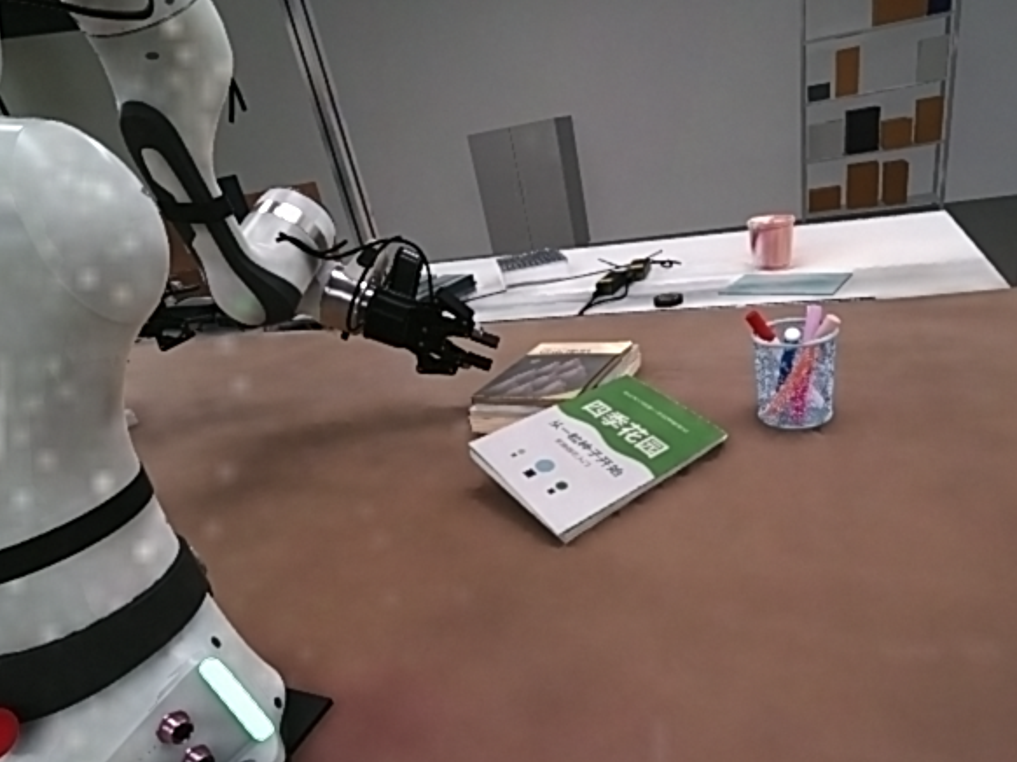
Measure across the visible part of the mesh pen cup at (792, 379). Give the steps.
True span ≈ 8.9 cm
Endpoints: (756, 380), (833, 378)
Apparent span = √((833 − 756)² + (380 − 378)²) = 77 px
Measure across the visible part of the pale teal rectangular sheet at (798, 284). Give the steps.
True span ≈ 22.2 cm
Endpoints: (730, 284), (843, 284)
Apparent span = 843 − 730 = 113 px
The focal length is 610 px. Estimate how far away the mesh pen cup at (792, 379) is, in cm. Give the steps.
Distance = focal length × true span / apparent span = 610 × 8.9 / 77 = 70.5 cm
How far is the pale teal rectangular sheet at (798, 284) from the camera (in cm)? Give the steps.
Distance = focal length × true span / apparent span = 610 × 22.2 / 113 = 119.8 cm
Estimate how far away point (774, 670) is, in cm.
41.2
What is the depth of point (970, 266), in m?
1.133
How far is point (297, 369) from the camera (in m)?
1.284
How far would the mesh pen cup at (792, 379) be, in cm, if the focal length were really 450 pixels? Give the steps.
Distance = focal length × true span / apparent span = 450 × 8.9 / 77 = 52.0 cm
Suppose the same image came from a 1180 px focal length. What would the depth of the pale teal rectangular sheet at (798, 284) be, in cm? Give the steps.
Distance = focal length × true span / apparent span = 1180 × 22.2 / 113 = 231.8 cm
